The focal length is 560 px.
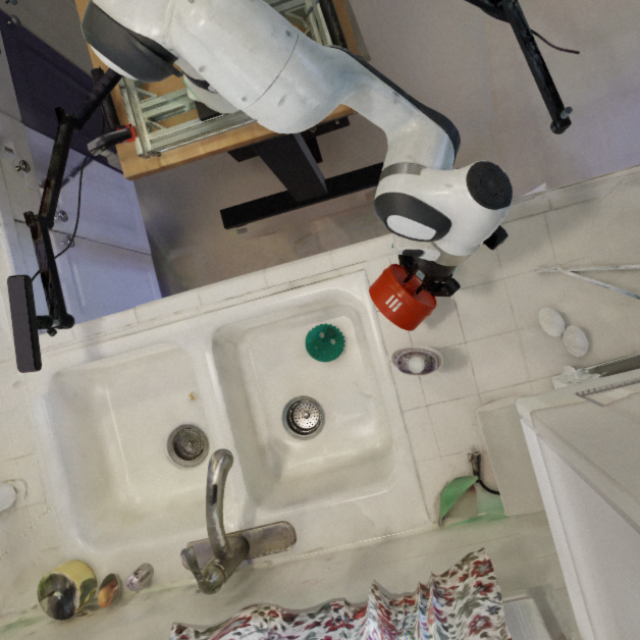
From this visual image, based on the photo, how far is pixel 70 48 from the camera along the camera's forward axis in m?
1.952

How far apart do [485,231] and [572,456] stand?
0.380m

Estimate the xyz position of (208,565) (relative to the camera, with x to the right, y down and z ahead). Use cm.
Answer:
(-21.5, 47.4, 110.9)

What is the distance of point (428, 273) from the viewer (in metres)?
0.913

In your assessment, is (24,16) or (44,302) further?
(24,16)

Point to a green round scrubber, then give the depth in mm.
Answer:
(316, 354), 1398 mm

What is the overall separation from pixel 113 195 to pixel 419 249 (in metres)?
1.477

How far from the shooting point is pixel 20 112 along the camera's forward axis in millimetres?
1582

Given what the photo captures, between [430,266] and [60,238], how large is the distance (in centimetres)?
117.6

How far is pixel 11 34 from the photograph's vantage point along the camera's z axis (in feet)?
5.364

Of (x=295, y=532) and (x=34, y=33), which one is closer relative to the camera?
(x=295, y=532)

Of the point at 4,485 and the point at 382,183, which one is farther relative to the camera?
the point at 4,485

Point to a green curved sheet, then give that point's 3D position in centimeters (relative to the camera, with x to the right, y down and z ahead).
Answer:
(463, 486), at (29.5, 34.2, 114.9)

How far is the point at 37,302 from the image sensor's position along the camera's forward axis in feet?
4.717

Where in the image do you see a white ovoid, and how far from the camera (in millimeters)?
[578,344], 1088 millimeters

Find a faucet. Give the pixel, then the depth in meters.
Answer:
(254, 543), 1.247 meters

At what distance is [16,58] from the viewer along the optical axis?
1.628 m

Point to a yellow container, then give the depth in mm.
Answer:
[72,585], 1257 mm

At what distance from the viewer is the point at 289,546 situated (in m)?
1.232

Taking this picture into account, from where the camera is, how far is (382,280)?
1039 millimetres

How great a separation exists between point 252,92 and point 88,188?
1.406 meters

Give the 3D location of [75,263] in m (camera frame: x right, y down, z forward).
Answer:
(-0.709, -0.166, 1.670)
